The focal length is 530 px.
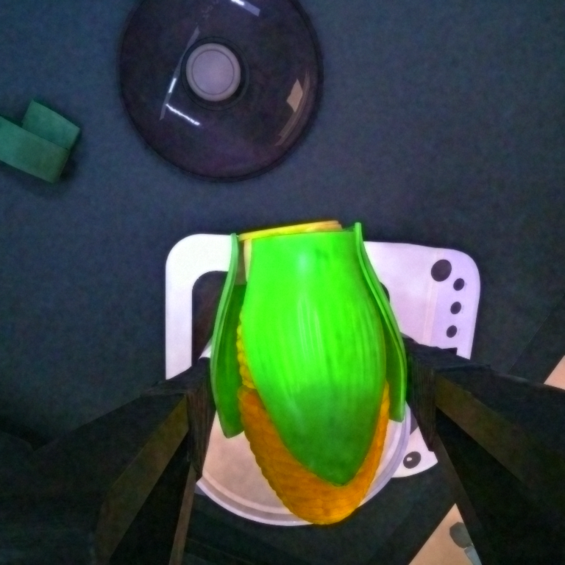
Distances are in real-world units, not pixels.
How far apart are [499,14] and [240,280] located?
245mm

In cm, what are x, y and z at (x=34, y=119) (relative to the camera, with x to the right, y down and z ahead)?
(-13.8, -9.1, 29.5)

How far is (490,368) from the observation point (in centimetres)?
12.3

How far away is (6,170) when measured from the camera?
1.013 feet

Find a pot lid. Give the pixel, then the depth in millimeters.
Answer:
(232, 111), 290 millimeters

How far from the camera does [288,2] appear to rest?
0.28 m

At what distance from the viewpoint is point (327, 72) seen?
0.30m

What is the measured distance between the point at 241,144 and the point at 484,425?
231 millimetres

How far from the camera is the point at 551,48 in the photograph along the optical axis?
29.8 cm

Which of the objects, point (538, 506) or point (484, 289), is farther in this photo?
point (484, 289)

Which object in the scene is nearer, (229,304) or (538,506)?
(538,506)

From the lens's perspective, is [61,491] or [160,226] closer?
[61,491]

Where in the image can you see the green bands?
[32,146]

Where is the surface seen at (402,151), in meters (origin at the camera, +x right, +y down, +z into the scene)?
(0.070, -0.077, 0.312)

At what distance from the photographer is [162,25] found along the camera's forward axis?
0.28m

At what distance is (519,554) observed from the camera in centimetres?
10.4

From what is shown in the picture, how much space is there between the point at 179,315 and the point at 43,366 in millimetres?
112

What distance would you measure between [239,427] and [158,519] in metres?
0.04

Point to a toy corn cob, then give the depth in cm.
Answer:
[338, 371], 11.7 cm

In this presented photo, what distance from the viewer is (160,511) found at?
0.386ft
